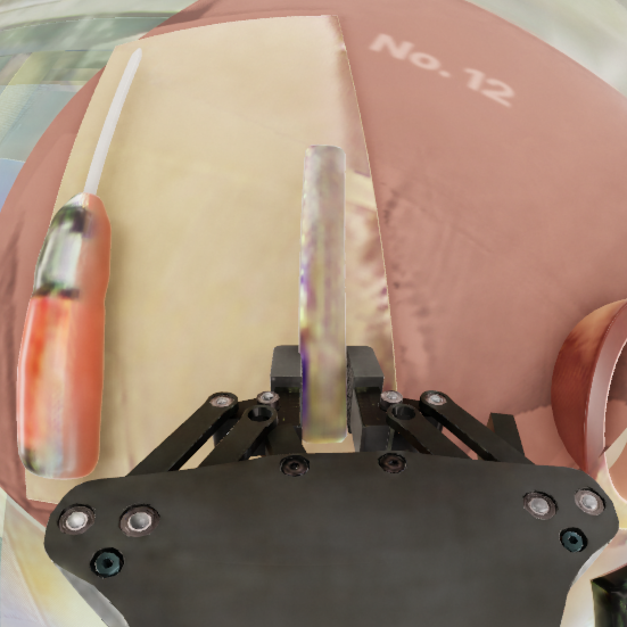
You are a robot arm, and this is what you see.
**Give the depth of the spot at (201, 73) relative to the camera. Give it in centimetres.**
Approx. 16.3 cm.

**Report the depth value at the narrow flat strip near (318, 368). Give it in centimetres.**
Approx. 9.9 cm.

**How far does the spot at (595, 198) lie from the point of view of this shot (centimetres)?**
Approx. 15.4 cm.

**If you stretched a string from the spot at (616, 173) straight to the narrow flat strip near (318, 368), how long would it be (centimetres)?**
Approx. 20.9 cm.

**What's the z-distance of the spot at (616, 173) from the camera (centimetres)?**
Approx. 15.7 cm.

